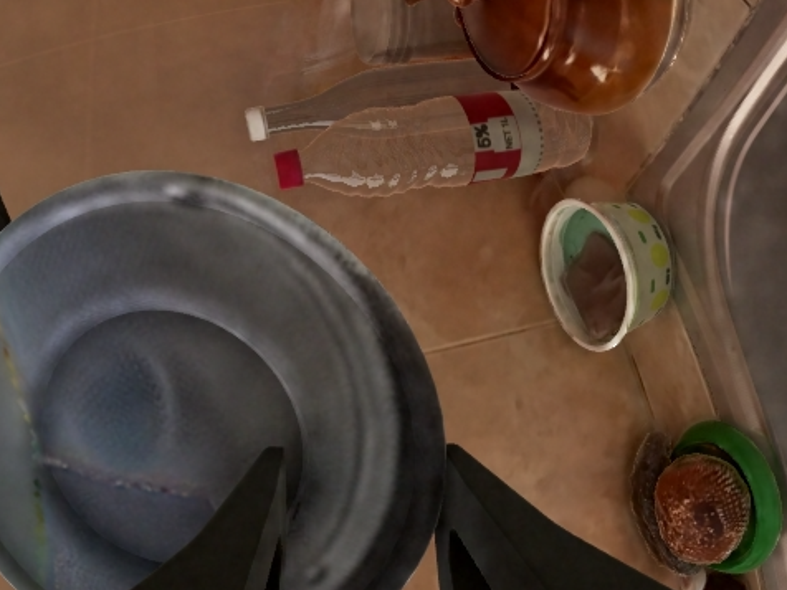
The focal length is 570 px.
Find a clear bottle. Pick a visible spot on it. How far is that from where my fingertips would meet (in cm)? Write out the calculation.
Where the fingertips would meet: at (361, 472), depth ≈ 9.6 cm
Clear bottle: at (389, 166), depth ≈ 44.6 cm
Forward = object depth − fingertip depth = 44.6 − 9.6 = 35.0 cm
Right of the fingertips ≈ 4.9 cm
Down from the fingertips ≈ -13.6 cm
Straight-line distance = √(forward² + right² + down²) = √(35.0² + 4.9² + (-13.6)²) = 37.9 cm
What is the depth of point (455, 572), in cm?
8.0
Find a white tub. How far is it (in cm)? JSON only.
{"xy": [650, 298], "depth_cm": 39.5}
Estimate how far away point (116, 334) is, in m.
0.100
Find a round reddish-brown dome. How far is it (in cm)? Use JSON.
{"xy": [695, 481], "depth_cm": 34.1}
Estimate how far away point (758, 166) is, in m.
0.323
